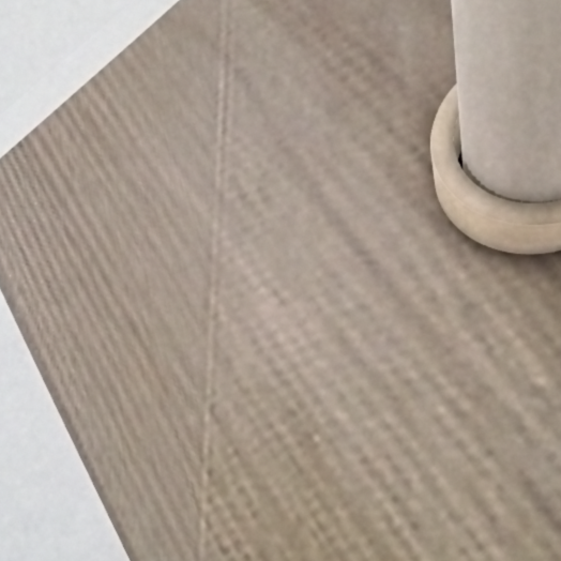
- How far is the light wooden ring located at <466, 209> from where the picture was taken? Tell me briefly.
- Maybe 11.7 cm.
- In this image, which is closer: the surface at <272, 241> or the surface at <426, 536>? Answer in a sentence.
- The closer one is the surface at <426, 536>.
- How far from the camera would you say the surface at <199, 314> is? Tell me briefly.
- 14.4 cm or so.
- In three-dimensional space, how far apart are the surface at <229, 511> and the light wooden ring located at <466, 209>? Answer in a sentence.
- It comes to 8.2 cm.
